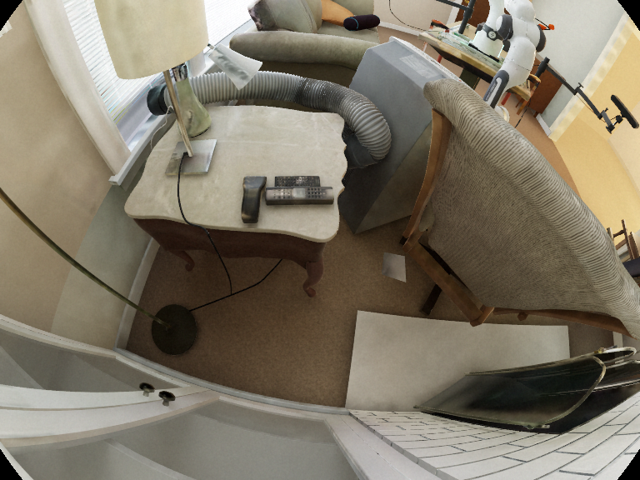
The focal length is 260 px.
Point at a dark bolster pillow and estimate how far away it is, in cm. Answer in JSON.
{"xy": [347, 22], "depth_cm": 166.9}
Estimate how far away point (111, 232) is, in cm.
83.6
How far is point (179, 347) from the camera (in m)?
0.987
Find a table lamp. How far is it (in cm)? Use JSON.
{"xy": [155, 47], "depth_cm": 31.9}
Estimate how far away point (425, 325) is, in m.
1.157
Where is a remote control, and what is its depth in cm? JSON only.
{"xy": [317, 198], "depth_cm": 69.9}
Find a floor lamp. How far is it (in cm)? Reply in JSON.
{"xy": [165, 328], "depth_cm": 100.7}
